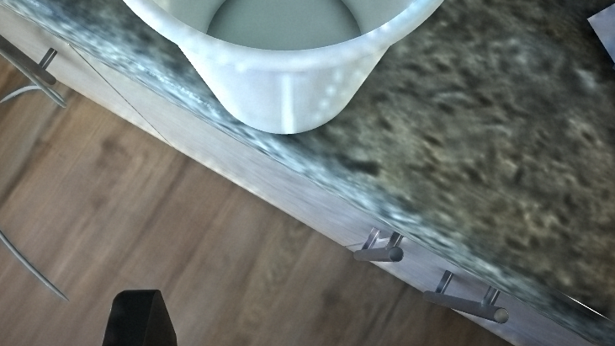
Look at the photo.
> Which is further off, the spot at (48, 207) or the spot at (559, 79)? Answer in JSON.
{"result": "spot at (48, 207)"}
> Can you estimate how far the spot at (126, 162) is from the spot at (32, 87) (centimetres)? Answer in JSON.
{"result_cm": 22.2}
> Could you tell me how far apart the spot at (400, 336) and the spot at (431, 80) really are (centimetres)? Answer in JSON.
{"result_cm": 90.4}
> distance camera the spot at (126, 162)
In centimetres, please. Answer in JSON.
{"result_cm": 107.6}
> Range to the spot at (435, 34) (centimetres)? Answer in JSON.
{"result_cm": 22.7}
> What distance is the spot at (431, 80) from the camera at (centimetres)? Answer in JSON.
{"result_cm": 22.4}
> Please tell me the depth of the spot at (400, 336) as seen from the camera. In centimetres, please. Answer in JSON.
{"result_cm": 104.6}
